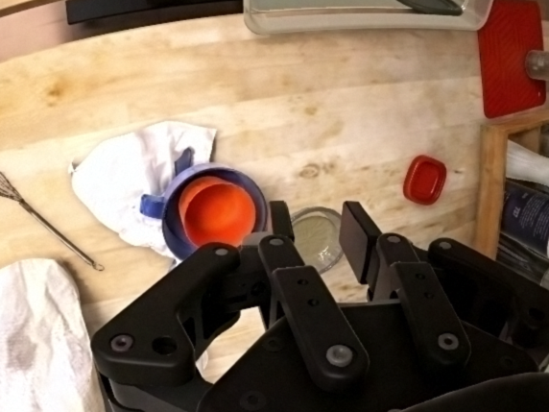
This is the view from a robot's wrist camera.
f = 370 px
Operator: I want to know how far the dark canister located at (537, 222) is from the camera. Round it. Use a full sentence.
Robot: The photo places the dark canister located at (537, 222) at a depth of 44 cm.
Operator: Does the camera see the spot at (498, 206) at a greater distance than the spot at (18, 282)?
Robot: Yes
Operator: Checking: how far is the white bag located at (33, 378) from my camera right now? Round it. Use a full sentence.
Robot: The white bag located at (33, 378) has a depth from the camera of 31 cm.
Operator: What's the depth of the spot at (439, 246) in this frame? Round it. Use a full sentence.
Robot: The camera's distance to the spot at (439, 246) comes out to 12 cm.
Operator: Looking at this photo, is the spot at (205, 182) or the spot at (215, 386) farther from where the picture was taken? Use a full sentence.
Robot: Of the spot at (205, 182) and the spot at (215, 386), the one farther from the camera is the spot at (205, 182).
Operator: Give the depth of the spot at (151, 131) relative to the camera. Round it. Use a full sentence.
Robot: The camera is separated from the spot at (151, 131) by 36 cm.
